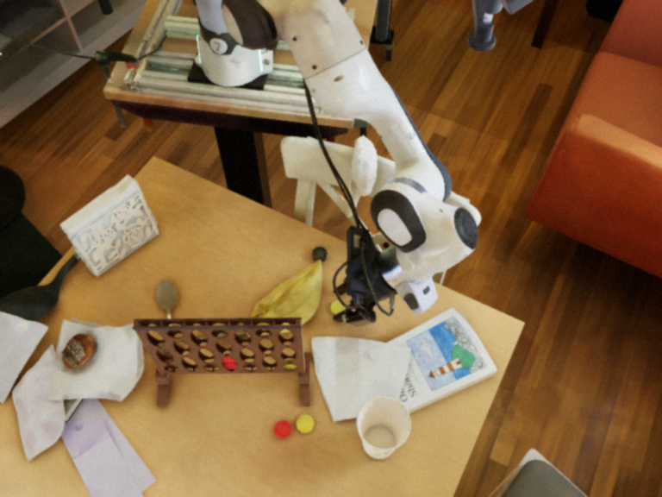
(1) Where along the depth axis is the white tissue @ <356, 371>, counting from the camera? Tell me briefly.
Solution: I'd say 119.4 cm.
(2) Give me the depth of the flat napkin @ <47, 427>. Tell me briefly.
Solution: Roughly 113.5 cm.
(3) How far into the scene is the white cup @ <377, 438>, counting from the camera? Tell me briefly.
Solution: About 114.1 cm.
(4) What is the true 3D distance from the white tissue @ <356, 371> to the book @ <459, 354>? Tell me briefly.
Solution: I'd say 19.5 cm.
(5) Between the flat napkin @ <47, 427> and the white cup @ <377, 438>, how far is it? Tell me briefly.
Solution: 58.2 cm
